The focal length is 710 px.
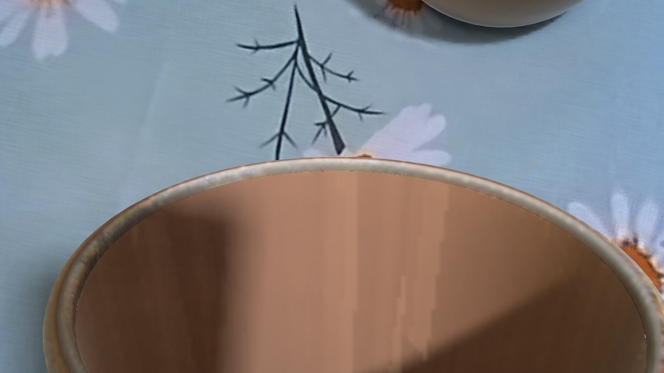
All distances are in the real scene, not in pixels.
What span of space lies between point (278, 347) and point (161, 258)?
1.30 inches

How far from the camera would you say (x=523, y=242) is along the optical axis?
110mm

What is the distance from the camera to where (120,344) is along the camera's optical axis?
99mm

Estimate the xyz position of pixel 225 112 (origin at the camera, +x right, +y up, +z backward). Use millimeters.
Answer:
(-38, 26, -253)

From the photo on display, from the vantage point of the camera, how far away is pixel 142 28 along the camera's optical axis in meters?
0.259

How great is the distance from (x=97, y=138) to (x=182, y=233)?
0.501 feet

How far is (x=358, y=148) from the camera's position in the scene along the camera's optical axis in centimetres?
25.1

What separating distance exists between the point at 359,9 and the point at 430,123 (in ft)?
0.167

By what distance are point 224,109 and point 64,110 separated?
0.057m

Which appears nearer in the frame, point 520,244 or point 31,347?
point 520,244

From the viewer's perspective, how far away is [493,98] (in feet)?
0.841

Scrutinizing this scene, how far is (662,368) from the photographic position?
2.88 inches

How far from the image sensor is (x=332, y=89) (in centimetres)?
25.6

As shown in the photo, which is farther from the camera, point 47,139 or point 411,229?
point 47,139

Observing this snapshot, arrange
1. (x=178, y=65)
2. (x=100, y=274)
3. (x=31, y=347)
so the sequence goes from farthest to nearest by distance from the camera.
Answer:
(x=178, y=65) > (x=31, y=347) > (x=100, y=274)

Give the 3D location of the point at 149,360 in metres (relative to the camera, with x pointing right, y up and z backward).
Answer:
(-0.028, -0.027, -0.108)

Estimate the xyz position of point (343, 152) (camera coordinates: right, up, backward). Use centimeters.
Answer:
(0.4, 1.2, -25.0)

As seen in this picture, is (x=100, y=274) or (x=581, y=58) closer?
(x=100, y=274)

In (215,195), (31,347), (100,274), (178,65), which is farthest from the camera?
(178,65)

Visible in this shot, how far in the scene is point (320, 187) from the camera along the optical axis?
4.77 inches

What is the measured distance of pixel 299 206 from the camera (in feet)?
0.399

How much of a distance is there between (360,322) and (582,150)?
6.02 inches

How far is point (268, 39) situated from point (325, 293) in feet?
0.498
